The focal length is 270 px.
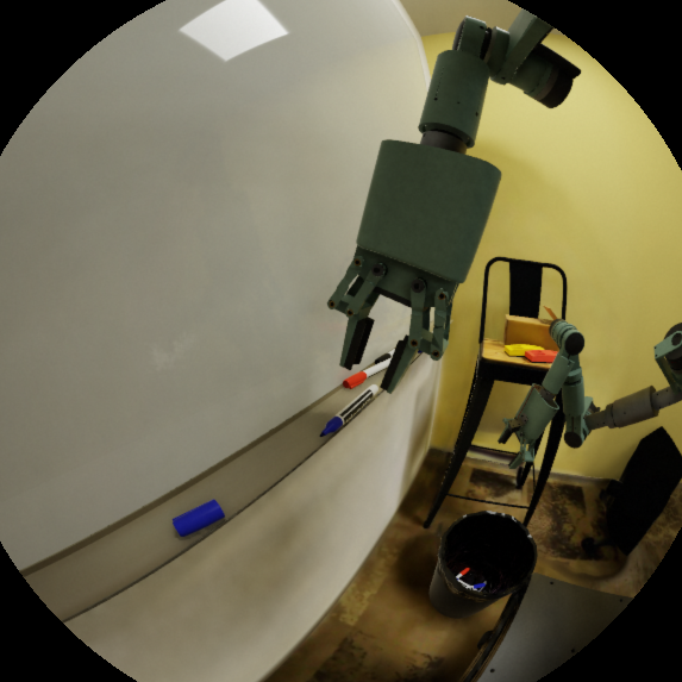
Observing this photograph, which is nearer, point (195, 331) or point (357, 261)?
point (195, 331)

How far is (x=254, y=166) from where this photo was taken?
18.9 centimetres

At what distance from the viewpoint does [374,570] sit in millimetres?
701

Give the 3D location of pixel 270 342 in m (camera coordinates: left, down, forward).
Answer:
(0.065, 0.001, 0.242)

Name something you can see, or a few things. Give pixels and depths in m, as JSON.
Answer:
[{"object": "chair", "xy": [525, 277], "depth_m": 0.855}, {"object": "black bin", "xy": [489, 556], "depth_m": 0.585}, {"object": "blue marker cap", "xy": [216, 513], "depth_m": 0.138}]

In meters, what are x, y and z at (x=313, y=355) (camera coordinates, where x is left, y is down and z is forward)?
(0.031, 0.016, 0.302)

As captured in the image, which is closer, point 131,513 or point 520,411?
point 131,513

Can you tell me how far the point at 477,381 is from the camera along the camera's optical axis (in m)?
0.735

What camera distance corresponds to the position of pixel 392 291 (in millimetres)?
210

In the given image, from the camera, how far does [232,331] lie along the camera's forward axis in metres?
0.203

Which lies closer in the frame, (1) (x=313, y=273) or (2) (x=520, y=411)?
(1) (x=313, y=273)

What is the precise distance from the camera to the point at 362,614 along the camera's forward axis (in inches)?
20.66

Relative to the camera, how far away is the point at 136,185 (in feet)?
0.369

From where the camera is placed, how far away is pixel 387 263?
0.206 m

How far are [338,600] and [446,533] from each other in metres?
0.437

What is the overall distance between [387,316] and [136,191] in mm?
429

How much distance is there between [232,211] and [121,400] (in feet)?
0.525

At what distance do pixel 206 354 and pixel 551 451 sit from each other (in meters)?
0.945
